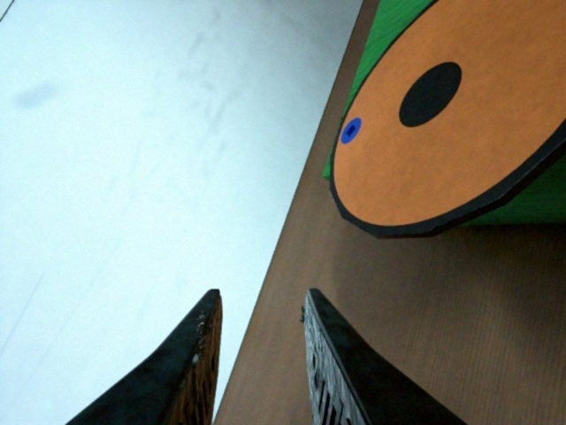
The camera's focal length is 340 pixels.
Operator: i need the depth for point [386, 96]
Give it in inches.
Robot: about 7.4 in
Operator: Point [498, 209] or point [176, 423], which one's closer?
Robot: point [176, 423]
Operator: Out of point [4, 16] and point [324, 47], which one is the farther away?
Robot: point [324, 47]
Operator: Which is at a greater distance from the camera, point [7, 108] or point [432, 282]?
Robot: point [7, 108]
